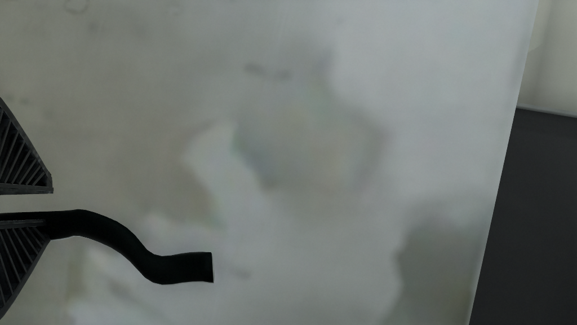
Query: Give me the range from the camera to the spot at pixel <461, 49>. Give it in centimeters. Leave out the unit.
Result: 23
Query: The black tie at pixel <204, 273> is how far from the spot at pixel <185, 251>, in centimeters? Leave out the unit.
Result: 6
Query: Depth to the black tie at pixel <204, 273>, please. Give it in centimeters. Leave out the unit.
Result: 18
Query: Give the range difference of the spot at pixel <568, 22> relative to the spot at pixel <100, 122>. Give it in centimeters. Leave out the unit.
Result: 69
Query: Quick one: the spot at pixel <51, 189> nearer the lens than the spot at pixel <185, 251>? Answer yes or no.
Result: Yes
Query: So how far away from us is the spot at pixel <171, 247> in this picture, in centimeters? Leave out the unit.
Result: 24
